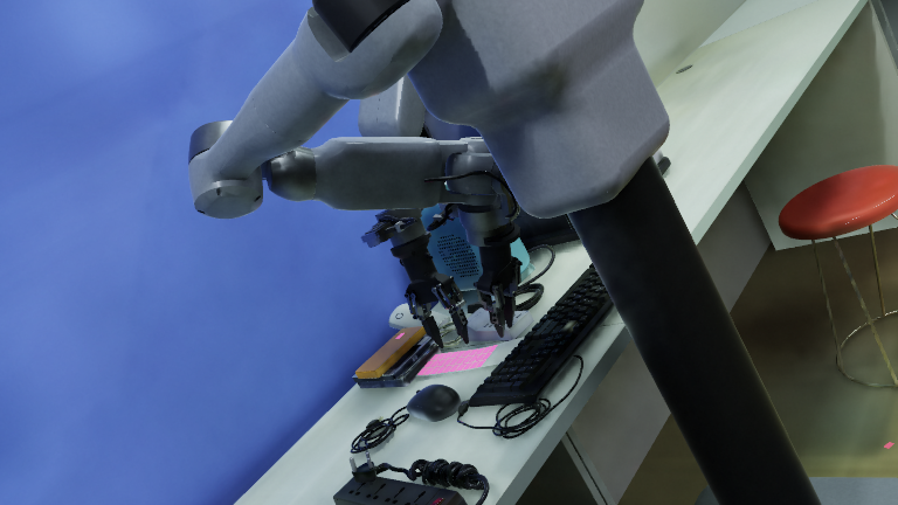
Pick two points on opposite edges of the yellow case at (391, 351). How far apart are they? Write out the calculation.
Physical span ≈ 14.6 cm
Endpoints: (362, 378), (420, 326)
Apparent span = √((420 - 362)² + (378 - 326)²) = 78 px
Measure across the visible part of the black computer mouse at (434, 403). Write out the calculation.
Physical span ≈ 6.0 cm
Endpoints: (434, 384), (434, 422)
Apparent span = 422 - 384 = 38 px
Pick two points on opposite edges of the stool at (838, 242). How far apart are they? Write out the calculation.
Physical span ≈ 50.4 cm
Endpoints: (838, 174), (838, 368)
Apparent span = 368 - 174 = 194 px
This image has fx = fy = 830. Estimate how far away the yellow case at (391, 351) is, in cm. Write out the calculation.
Distance from the camera = focal length · physical span / apparent span = 830 · 14.6 / 78 = 155.4 cm
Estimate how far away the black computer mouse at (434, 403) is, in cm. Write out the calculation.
Distance from the camera = focal length · physical span / apparent span = 830 · 6.0 / 38 = 131.1 cm
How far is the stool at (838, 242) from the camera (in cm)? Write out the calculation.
Distance from the camera = focal length · physical span / apparent span = 830 · 50.4 / 194 = 215.6 cm
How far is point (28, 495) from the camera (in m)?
1.18
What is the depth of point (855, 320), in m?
2.31
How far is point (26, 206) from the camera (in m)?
1.25
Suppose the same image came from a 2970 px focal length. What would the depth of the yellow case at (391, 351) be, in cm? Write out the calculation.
Distance from the camera = focal length · physical span / apparent span = 2970 · 14.6 / 78 = 555.9 cm
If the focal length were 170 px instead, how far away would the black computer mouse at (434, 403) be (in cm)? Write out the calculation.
Distance from the camera = focal length · physical span / apparent span = 170 · 6.0 / 38 = 26.8 cm
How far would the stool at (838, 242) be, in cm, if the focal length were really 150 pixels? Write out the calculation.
Distance from the camera = focal length · physical span / apparent span = 150 · 50.4 / 194 = 39.0 cm
